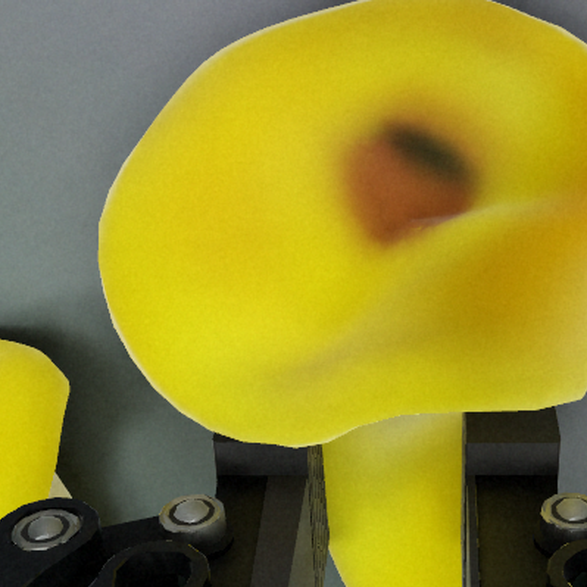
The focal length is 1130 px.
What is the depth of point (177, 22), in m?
0.121
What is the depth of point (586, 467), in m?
0.144
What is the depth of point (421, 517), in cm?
10.4
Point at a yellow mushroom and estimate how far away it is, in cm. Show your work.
Pixel: (422, 150)
Opposite edges: (131, 152), (580, 398)
Size in the image = √((580 - 131)² + (398 - 152)²) = 512 px
Actual size ≈ 3.8 cm
Distance = focal length × actual size / size in the image = 1130 × 3.8 / 512 = 8.4 cm
